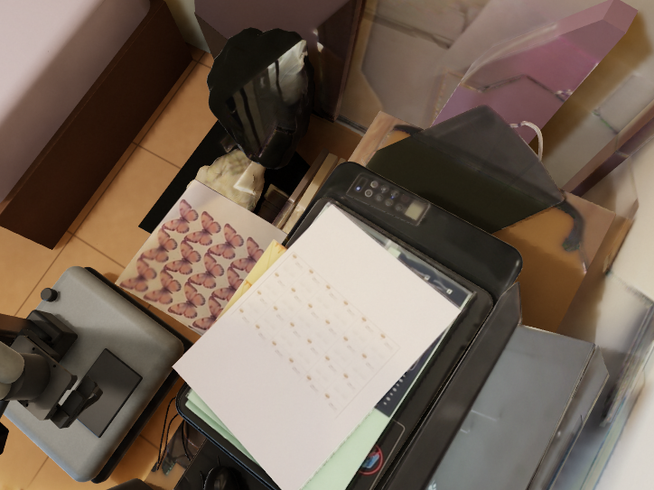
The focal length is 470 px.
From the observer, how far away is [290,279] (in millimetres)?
597

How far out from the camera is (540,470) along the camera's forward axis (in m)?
0.451

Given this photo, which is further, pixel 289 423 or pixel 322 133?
pixel 322 133

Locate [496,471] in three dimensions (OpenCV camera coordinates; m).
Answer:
(0.168, 0.228, 0.480)

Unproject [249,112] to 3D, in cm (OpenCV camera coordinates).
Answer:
(-21.0, -35.6, 124.9)

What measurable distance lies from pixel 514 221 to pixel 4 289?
1687 mm

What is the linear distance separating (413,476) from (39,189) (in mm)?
1440

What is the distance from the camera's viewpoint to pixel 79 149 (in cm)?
151.4

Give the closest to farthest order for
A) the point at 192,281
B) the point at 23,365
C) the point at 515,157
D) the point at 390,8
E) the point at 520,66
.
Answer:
1. the point at 23,365
2. the point at 192,281
3. the point at 515,157
4. the point at 520,66
5. the point at 390,8

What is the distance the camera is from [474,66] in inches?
44.00

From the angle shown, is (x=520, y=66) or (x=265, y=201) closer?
(x=520, y=66)

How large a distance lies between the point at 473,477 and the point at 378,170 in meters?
0.487

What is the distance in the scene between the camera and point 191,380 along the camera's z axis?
0.565m

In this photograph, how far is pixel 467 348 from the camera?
1.914 ft

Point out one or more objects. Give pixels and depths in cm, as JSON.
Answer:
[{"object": "green sheet", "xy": [344, 467], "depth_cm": 53.1}, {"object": "yellow paper sheet", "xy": [276, 248], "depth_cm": 61.8}, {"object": "white paper sheet", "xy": [310, 383], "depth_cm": 55.8}]

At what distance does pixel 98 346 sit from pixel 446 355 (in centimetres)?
110.9

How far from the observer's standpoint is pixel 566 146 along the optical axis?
1.254 meters

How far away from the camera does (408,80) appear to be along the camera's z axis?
4.418ft
